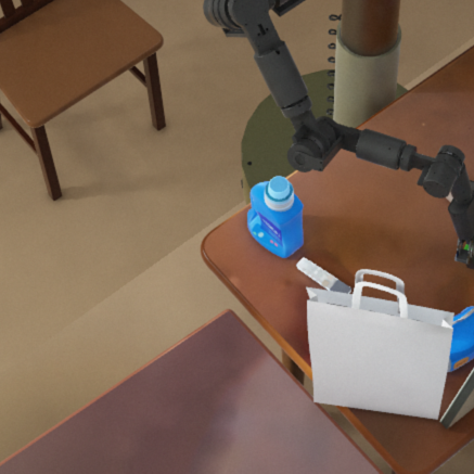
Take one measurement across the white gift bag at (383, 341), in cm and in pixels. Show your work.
Actual size ~ 29.3 cm
Edges: (308, 331), (450, 351)
Size in the image = sqrt((450 - 308)**2 + (351 - 331)**2) = 143 px
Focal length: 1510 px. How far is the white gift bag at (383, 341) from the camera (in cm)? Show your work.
Depth = focal length * actual size / size in the image = 1510 * 29.3 / 143 = 309.4 cm
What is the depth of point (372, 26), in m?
3.501
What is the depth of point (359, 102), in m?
3.749
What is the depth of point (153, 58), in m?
4.314
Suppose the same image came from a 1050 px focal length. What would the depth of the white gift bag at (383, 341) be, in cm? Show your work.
Depth = focal length * actual size / size in the image = 1050 * 29.3 / 143 = 215.1 cm
